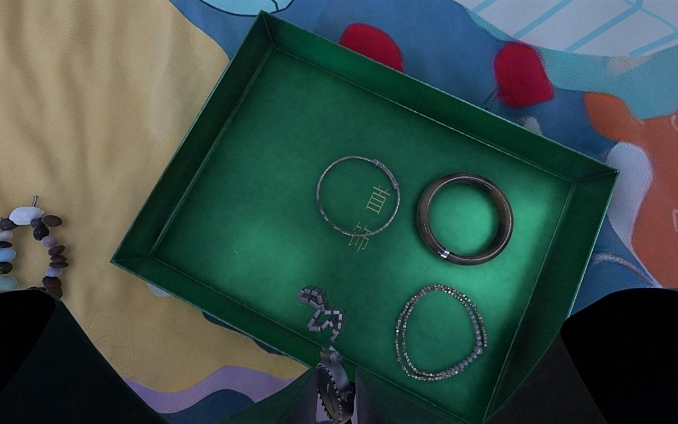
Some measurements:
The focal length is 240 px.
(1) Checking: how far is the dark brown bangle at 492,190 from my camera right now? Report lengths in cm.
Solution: 19.2
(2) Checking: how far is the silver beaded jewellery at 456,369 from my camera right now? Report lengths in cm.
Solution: 18.2
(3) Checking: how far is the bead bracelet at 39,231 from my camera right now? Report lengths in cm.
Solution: 19.0
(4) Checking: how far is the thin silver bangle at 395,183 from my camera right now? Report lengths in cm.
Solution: 20.0
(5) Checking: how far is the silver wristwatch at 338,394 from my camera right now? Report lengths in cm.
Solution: 8.8
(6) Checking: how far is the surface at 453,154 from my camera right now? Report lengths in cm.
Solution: 20.6
